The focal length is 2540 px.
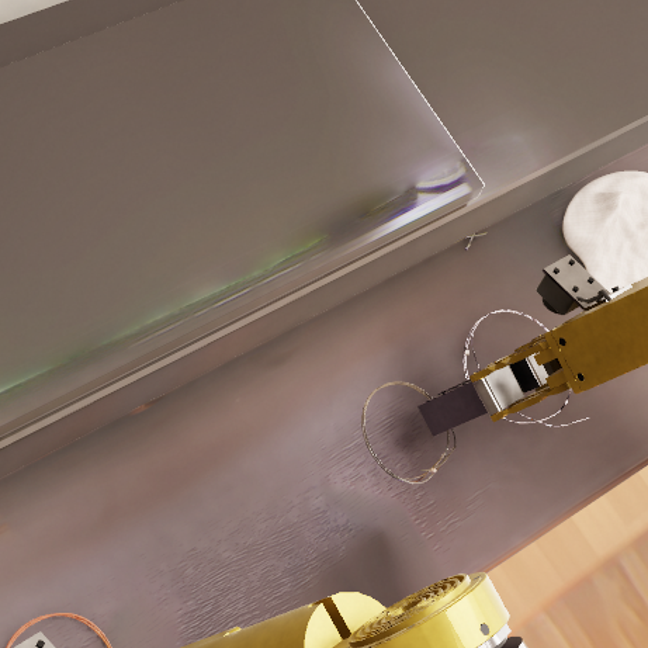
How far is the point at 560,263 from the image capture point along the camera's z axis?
1508 mm

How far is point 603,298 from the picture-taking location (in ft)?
4.875

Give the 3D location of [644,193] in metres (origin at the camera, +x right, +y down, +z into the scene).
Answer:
(0.229, -0.093, 1.816)

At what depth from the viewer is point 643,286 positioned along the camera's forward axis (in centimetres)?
144.3

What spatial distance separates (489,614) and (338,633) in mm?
71

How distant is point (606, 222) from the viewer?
1760mm

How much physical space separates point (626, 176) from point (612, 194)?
0.042 metres

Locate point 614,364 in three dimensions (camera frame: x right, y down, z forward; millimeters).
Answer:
(166, 23, 1453)

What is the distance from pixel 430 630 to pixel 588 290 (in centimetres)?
63.1

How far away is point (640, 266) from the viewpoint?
5.869 feet

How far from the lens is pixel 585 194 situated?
178.6 centimetres

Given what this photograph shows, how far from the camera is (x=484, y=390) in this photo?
1.530 metres

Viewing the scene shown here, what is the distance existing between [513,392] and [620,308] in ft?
0.422

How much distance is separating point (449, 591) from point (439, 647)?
25 millimetres

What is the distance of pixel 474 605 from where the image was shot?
90.3 centimetres

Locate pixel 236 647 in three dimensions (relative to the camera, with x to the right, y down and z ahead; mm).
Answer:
(-34, 125, 981)

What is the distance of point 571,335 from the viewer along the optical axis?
146.6 cm
